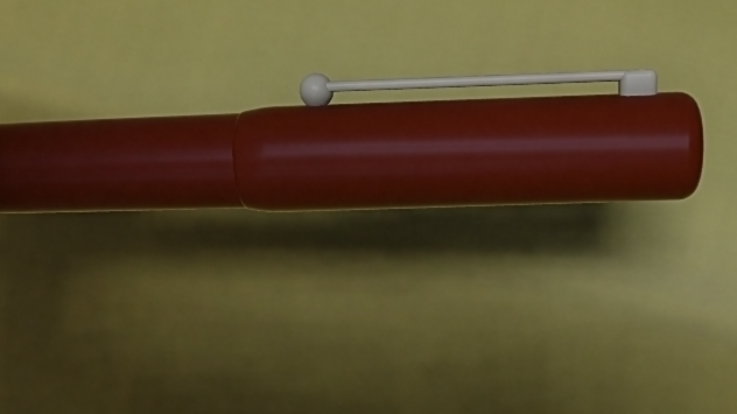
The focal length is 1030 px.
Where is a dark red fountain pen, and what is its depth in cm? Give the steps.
Position in the image: (47, 174)
Edge pixels: (120, 118), (123, 210)
Size in pixels = sqrt((123 - 120)^2 + (210 - 118)^2) = 92 px
True size: about 1.3 cm
Distance from the camera = focal length * true size / size in pixels = 1030 * 1.3 / 92 = 14.6 cm
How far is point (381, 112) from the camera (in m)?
0.14
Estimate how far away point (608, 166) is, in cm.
13.4
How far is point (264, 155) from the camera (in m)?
0.14
